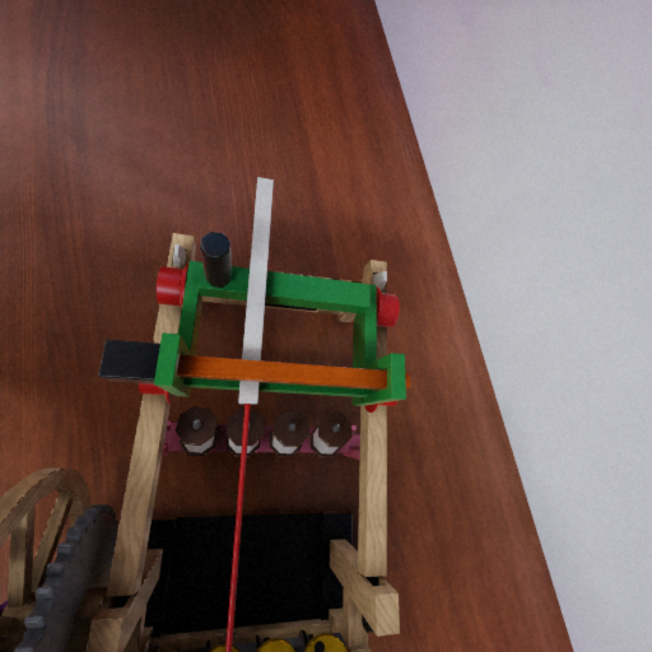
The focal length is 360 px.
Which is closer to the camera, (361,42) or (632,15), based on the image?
(632,15)

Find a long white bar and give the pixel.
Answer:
(266, 186)

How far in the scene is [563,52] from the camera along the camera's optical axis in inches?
10.76

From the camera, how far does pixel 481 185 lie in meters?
0.371

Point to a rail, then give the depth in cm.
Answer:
(158, 414), 21.9 cm

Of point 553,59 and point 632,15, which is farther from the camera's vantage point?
point 553,59

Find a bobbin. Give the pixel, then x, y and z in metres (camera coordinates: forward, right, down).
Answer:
[195, 439], at (0.235, -0.085, 0.074)

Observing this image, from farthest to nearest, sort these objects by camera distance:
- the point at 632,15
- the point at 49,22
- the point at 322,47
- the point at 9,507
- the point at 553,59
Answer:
1. the point at 322,47
2. the point at 49,22
3. the point at 553,59
4. the point at 632,15
5. the point at 9,507

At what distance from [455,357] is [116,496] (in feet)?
1.126

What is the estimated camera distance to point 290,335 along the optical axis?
0.357 metres

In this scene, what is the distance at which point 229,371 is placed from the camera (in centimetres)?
18.2

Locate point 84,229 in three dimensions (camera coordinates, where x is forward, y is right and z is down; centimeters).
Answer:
(33.5, -22.5, -9.0)

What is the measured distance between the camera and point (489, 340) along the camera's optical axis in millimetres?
392

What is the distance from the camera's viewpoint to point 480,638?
0.326 metres

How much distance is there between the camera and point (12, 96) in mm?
352

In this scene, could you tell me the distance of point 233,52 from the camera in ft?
1.413

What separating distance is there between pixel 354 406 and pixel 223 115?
0.351 m

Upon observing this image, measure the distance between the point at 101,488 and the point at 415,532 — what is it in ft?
0.903

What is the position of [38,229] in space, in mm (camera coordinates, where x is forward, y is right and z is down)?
(326, -260, -87)

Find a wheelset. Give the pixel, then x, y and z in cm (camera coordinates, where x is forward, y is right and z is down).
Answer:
[166,290], at (21.8, -9.7, -2.1)

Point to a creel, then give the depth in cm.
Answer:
[296,438], 25.1 cm

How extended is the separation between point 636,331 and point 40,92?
56.8 cm
